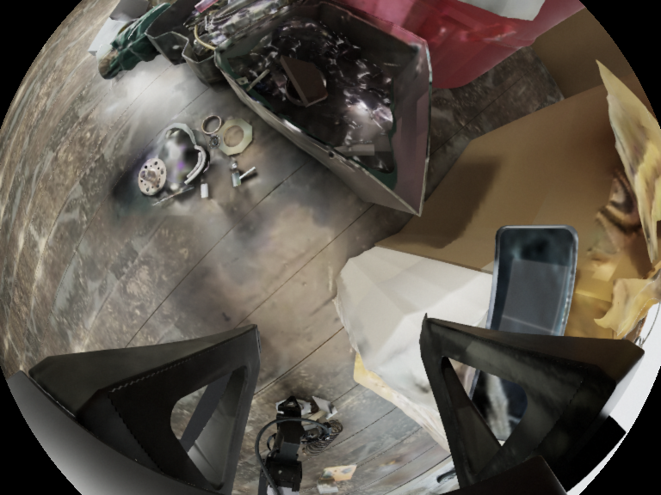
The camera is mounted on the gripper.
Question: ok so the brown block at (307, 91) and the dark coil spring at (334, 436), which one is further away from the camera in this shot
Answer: The dark coil spring.

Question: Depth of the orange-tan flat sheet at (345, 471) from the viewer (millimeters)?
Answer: Roughly 677 millimeters.

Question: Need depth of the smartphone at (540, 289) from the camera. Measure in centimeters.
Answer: Roughly 11.7 centimeters.

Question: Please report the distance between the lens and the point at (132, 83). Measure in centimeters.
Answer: Roughly 45.0 centimeters.

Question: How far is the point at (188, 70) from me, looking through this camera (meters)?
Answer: Roughly 0.477 meters.

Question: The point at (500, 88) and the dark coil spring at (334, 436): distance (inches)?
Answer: Roughly 51.7 inches.

